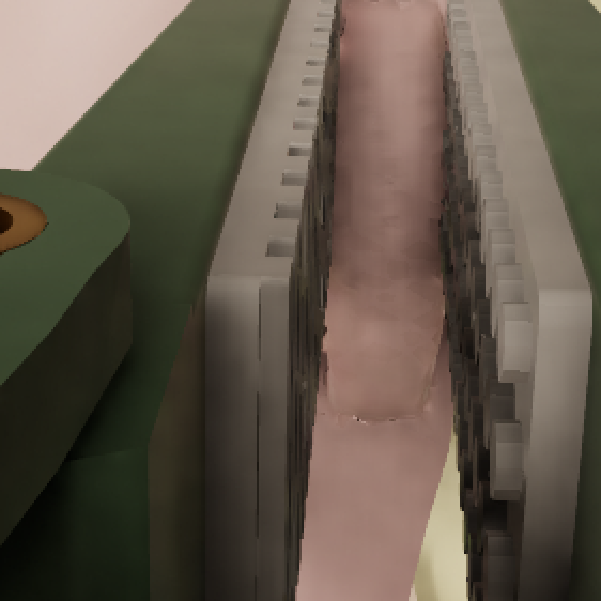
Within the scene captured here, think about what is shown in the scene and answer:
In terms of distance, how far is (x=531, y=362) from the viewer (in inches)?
2.26

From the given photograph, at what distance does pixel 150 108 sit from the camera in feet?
0.241

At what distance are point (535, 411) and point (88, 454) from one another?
0.068 ft

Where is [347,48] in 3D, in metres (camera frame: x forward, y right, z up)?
(0.119, 0.004, 0.020)

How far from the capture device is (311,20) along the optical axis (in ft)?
0.315

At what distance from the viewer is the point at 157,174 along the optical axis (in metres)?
0.064

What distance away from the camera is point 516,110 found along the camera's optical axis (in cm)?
7.8

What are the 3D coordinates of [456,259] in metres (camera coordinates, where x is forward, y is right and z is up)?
(0.092, 0.009, 0.002)

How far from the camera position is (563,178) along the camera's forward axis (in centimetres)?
6.6

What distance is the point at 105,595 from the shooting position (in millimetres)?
44

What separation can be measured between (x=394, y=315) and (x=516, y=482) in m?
0.056

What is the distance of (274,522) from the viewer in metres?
0.060

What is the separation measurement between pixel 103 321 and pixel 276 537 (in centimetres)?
2.0

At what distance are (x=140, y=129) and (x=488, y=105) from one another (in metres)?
0.022

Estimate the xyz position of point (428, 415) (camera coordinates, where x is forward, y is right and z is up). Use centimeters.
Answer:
(13.0, 1.1, -1.0)

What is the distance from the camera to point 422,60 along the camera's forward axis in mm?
117
